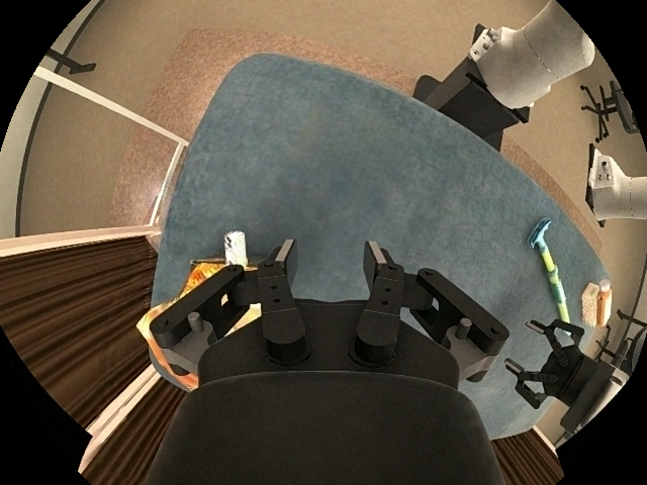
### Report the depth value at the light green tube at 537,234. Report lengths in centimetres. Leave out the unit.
32.4

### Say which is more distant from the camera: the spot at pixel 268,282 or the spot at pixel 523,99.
spot at pixel 523,99

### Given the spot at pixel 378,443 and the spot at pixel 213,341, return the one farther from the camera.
spot at pixel 213,341

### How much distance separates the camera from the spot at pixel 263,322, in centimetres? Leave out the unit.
6.4

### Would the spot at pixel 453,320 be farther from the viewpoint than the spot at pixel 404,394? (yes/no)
Yes.

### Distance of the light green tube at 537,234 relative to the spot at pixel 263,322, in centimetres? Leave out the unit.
51.8

